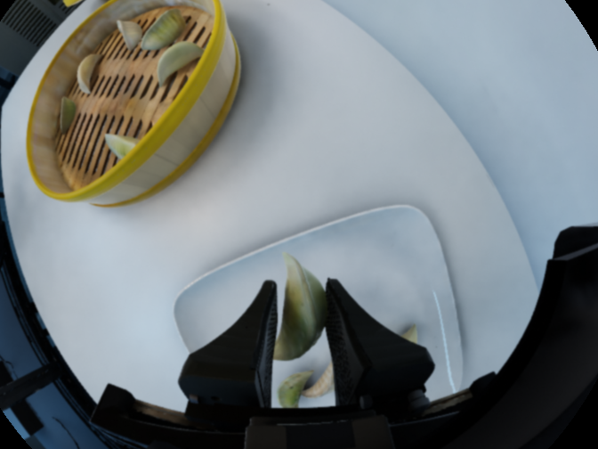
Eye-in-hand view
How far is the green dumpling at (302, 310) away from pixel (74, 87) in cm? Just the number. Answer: 36.5
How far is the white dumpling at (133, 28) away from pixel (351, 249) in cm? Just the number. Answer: 33.5
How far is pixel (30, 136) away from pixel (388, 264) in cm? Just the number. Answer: 40.0
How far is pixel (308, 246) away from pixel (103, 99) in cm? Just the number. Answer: 26.5
